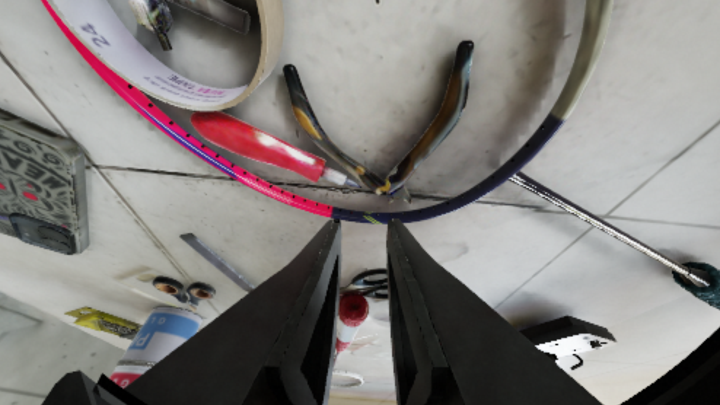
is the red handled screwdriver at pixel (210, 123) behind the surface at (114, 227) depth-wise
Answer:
no
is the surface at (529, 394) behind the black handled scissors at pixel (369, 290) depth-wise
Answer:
no
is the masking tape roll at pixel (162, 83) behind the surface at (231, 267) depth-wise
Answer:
no
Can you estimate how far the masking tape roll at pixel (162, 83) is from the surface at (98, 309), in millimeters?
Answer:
Straight line: 477 mm.
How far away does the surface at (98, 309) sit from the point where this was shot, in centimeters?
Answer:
38.7 cm from the camera.
